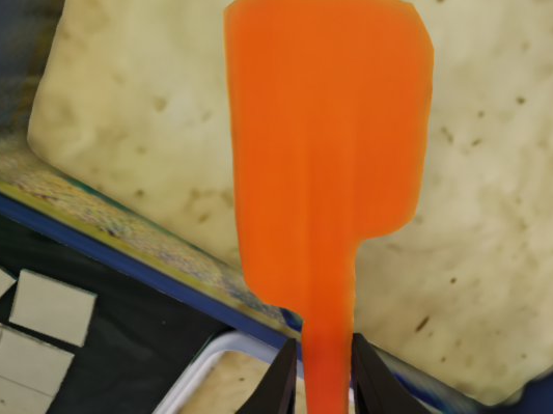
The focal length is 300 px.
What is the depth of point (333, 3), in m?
0.068
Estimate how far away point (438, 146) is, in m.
0.156
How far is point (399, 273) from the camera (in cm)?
18.4
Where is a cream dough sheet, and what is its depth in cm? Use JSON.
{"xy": [42, 298], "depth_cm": 20.9}
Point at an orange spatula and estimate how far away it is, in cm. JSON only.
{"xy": [339, 85], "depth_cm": 7.4}
